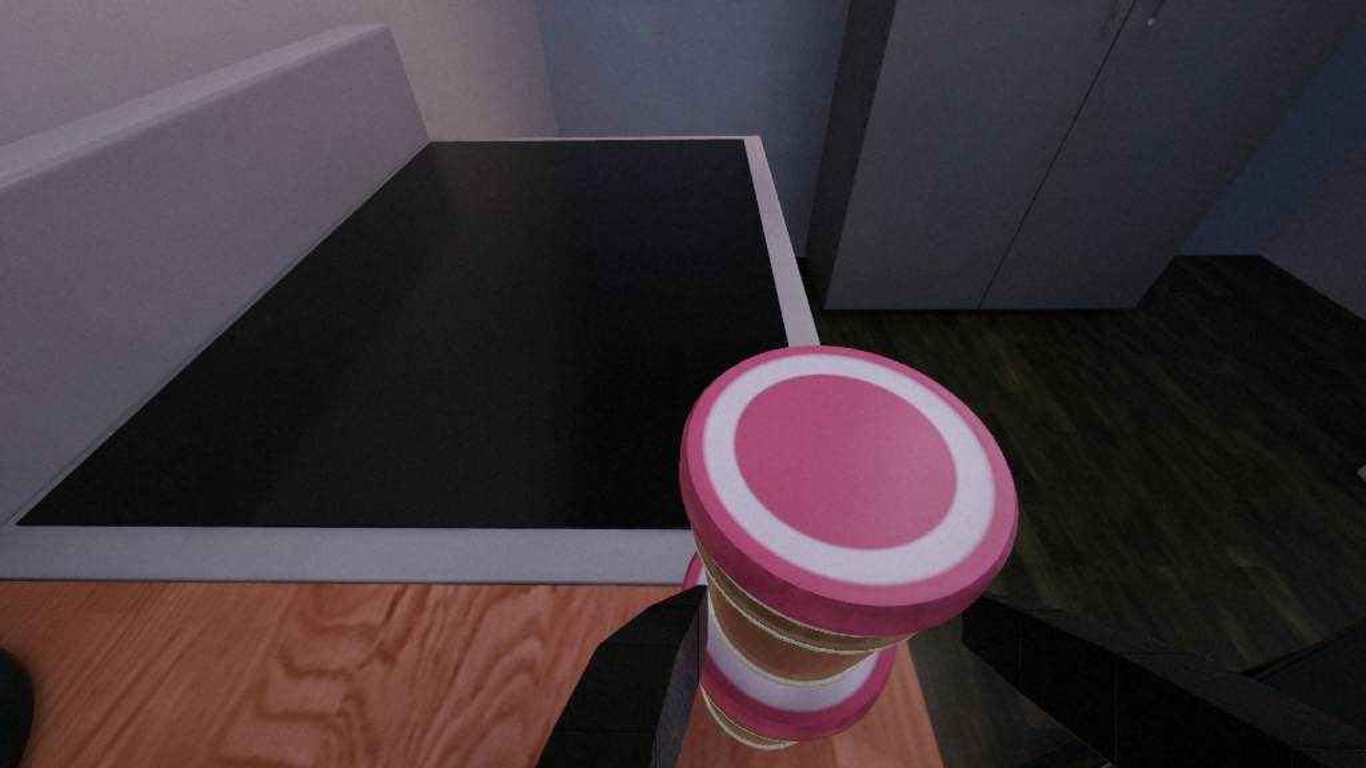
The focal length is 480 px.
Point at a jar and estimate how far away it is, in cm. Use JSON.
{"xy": [879, 474], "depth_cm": 11.7}
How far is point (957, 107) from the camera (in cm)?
139.3
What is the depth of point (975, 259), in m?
1.737
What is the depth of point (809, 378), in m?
0.140
